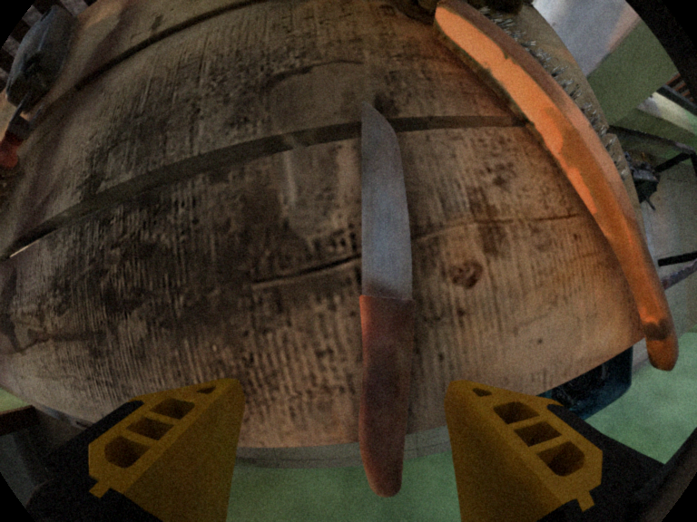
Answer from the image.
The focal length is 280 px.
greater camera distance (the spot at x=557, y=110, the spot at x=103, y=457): spot at x=557, y=110
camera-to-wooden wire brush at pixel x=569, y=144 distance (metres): 0.097
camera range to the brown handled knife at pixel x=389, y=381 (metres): 0.100
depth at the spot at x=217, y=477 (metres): 0.062
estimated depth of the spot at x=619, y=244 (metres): 0.095
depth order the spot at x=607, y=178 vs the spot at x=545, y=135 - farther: spot at x=545, y=135
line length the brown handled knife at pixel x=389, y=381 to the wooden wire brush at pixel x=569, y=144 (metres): 0.136
